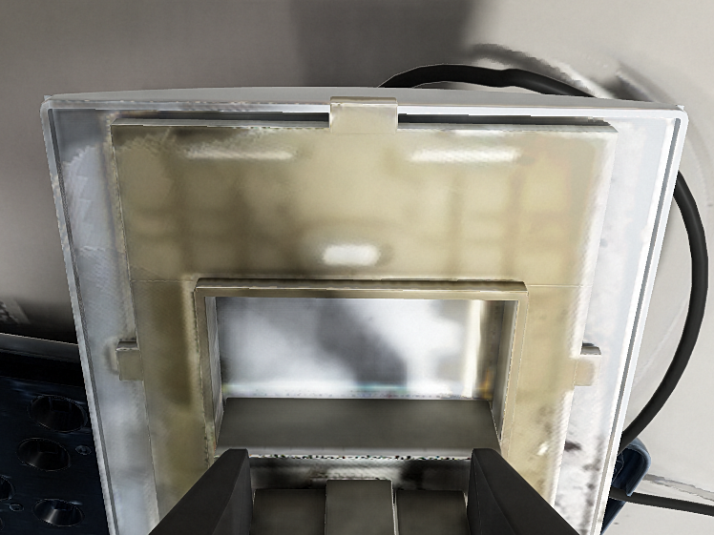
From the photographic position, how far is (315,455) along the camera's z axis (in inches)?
4.72

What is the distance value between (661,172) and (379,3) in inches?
2.49

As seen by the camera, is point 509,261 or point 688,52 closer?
point 509,261

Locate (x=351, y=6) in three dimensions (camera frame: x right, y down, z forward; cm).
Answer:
(-0.1, -4.8, 14.9)

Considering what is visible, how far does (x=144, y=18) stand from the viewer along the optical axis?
0.151 meters

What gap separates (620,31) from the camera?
15.1 cm

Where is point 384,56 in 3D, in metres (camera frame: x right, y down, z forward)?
(0.005, -0.040, 0.155)

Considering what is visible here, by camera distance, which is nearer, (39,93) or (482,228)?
(482,228)

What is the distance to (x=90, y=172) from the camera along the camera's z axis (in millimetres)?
111

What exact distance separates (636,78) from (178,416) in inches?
4.18

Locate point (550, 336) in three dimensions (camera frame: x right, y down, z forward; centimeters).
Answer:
(2.9, 1.0, 12.2)

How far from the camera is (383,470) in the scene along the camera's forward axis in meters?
0.121

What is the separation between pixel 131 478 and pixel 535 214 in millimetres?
80

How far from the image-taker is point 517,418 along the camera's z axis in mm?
129

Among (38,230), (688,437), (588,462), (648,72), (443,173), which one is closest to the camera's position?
(443,173)

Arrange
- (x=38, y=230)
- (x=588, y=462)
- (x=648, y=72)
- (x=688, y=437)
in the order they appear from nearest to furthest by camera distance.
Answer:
(x=588, y=462) < (x=648, y=72) < (x=38, y=230) < (x=688, y=437)

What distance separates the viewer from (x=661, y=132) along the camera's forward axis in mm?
109

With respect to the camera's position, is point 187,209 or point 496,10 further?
point 496,10

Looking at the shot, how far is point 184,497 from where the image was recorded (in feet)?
0.312

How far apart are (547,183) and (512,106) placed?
12mm

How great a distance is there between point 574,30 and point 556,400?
2.74 inches

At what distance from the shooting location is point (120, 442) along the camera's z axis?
0.133m
